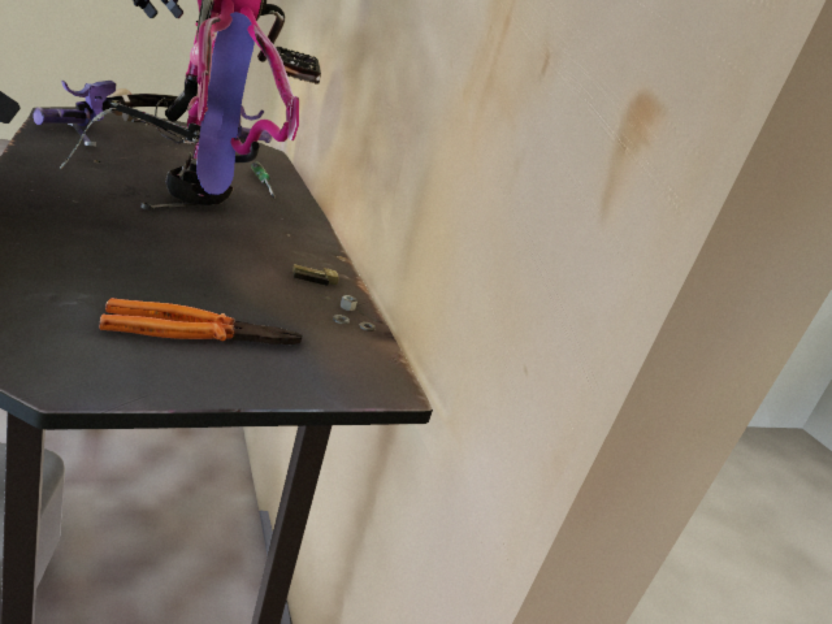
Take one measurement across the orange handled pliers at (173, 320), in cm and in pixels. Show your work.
True size ~ 22.2 cm
Endpoints: (103, 314), (298, 333)
Size in the image = sqrt((298 - 103)**2 + (333 - 314)**2) = 196 px
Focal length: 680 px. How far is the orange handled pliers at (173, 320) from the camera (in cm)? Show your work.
Depth = focal length * true size / size in the image = 680 * 22.2 / 196 = 77.0 cm
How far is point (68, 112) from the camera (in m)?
1.377
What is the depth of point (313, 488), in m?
0.944
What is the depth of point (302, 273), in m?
1.026
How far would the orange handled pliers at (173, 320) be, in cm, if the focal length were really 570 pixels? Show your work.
Depth = focal length * true size / size in the image = 570 * 22.2 / 196 = 64.6 cm
